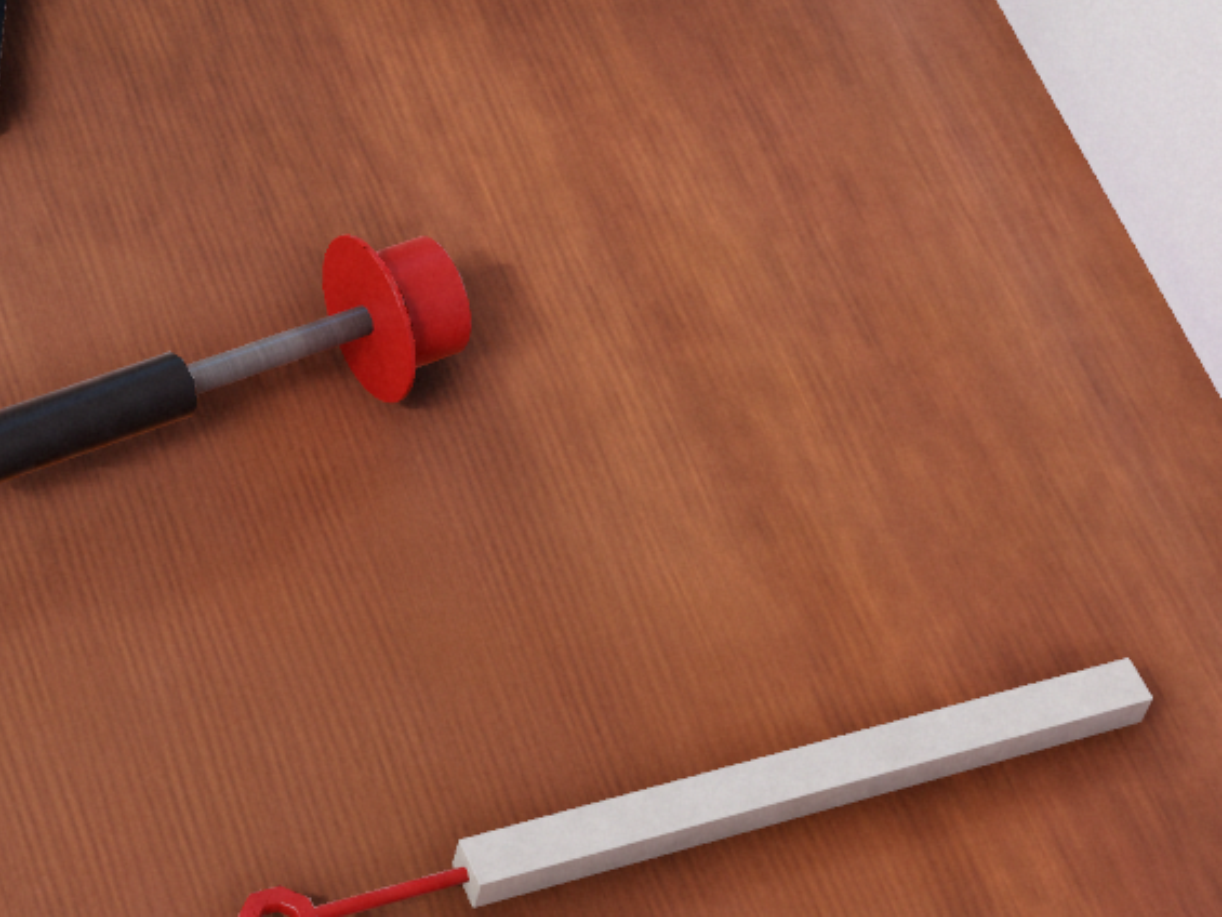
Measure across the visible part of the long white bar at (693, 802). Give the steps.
True size ≈ 1.2 cm
Edge pixels: (687, 778), (705, 843)
Size in pixels = √((705 - 687)² + (843 - 778)²) = 67 px
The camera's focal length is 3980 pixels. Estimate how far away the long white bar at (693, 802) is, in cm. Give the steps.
Depth = focal length · true size / size in pixels = 3980 · 1.2 / 67 = 71.3 cm
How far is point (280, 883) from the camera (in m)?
0.71
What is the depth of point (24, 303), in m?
0.78
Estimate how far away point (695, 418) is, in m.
0.79
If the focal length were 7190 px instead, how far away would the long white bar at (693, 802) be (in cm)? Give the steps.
Depth = focal length · true size / size in pixels = 7190 · 1.2 / 67 = 128.8 cm
